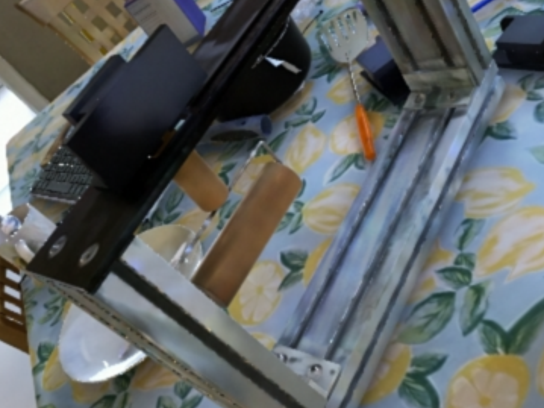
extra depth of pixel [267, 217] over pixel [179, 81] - 6.2 cm
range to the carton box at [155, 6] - 119.5 cm
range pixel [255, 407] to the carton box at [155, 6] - 96.4 cm
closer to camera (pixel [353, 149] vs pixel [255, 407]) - pixel [255, 407]
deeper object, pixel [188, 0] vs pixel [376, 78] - pixel [188, 0]
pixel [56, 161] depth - 118.3 cm
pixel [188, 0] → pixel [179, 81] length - 93.6 cm
